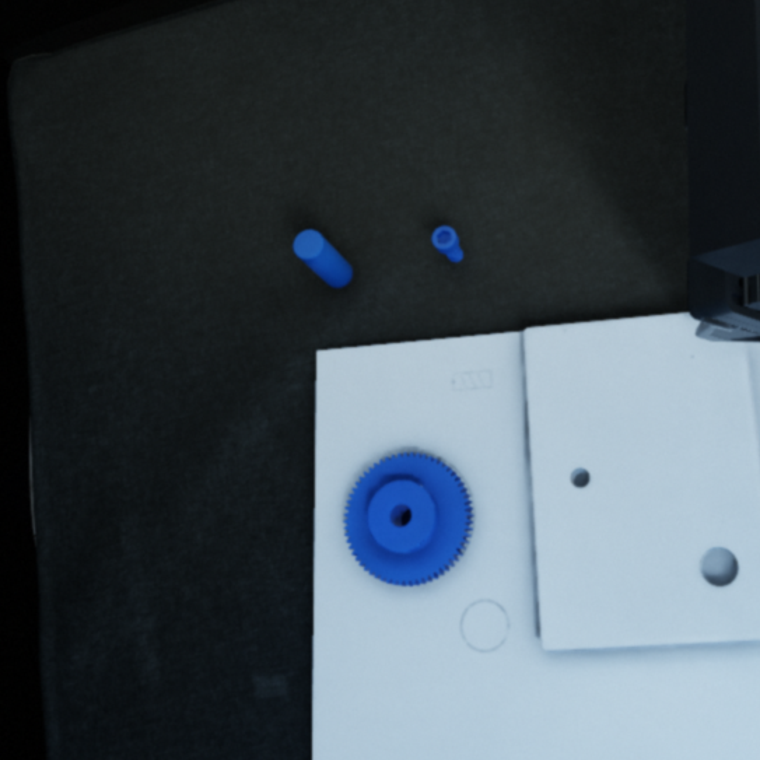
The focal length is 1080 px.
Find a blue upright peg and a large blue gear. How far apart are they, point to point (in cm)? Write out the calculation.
Blue upright peg: at (331, 263), depth ≈ 55.0 cm
Large blue gear: at (391, 480), depth ≈ 52.3 cm
Offset in the image plane ≈ 11.0 cm
Depth offset = 55.0 - 52.3 = 2.7 cm
Straight-line distance = sqrt(offset in the image plane^2 + depth offset^2) = sqrt(11.0^2 + 2.7^2) = 11.3 cm
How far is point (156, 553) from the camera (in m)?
0.55
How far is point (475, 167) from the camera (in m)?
0.59
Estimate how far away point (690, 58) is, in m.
0.32
